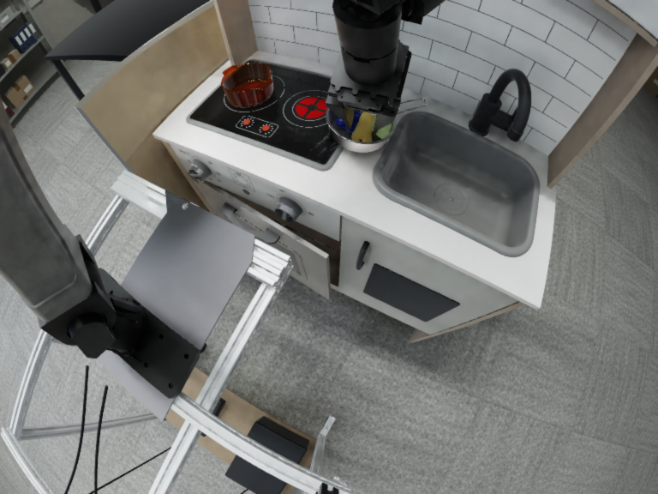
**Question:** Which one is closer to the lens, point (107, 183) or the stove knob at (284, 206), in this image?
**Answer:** The stove knob at (284, 206)

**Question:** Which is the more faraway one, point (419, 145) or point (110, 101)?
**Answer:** Point (419, 145)

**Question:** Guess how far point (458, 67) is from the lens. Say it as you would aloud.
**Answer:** Fifteen inches

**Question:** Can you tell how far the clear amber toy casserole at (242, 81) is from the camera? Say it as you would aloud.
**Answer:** Eighteen inches

